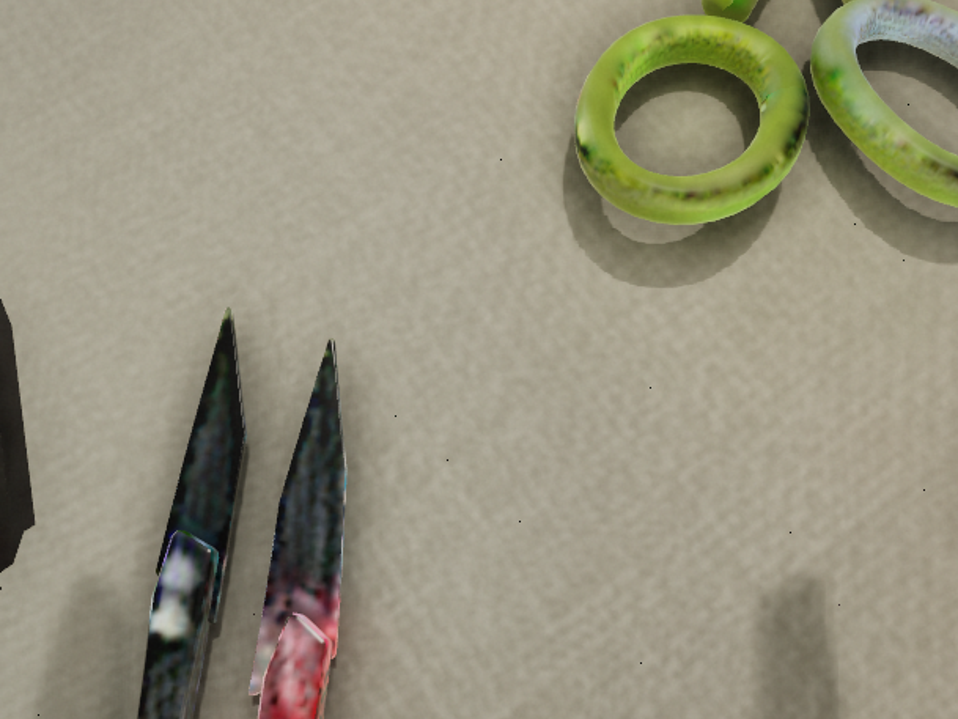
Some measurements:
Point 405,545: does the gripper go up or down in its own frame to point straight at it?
Down.

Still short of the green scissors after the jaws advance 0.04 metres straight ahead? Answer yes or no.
Yes.

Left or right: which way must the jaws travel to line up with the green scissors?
Right.

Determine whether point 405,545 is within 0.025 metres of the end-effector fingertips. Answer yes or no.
No.

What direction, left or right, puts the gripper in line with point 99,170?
Left.

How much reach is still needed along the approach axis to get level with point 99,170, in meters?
About 0.066 metres.

